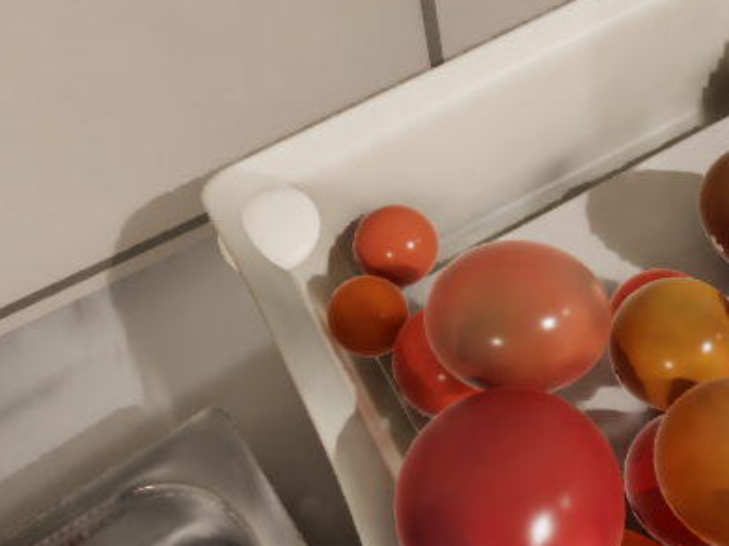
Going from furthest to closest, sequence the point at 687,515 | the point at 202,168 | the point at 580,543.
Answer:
the point at 202,168
the point at 687,515
the point at 580,543

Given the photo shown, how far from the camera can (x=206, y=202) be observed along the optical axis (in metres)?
0.38

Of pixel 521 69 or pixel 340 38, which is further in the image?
pixel 340 38

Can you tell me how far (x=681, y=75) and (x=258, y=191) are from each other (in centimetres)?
25.3

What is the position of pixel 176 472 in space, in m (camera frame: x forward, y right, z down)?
(0.353, -0.080, 0.085)

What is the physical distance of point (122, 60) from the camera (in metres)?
0.39

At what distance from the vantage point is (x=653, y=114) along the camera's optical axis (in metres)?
0.47

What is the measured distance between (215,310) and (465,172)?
167mm

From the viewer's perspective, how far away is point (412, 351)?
358 millimetres

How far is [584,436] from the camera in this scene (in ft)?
0.84

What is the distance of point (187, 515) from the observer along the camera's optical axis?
14.58 inches

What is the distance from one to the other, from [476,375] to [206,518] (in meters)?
0.16

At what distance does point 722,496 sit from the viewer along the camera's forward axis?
0.25 metres

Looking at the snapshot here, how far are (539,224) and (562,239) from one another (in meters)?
0.02

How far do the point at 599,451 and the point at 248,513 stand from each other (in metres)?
0.15

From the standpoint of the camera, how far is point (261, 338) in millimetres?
461

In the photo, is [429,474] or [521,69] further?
[521,69]

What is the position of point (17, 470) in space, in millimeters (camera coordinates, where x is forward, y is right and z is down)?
(449, -187, 106)

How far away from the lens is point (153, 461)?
356mm

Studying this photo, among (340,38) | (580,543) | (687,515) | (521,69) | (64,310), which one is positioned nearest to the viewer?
(580,543)

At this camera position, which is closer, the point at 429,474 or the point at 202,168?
the point at 429,474

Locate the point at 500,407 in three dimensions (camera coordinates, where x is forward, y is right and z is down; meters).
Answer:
(0.260, 0.044, 0.043)

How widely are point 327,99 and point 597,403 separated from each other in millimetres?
223
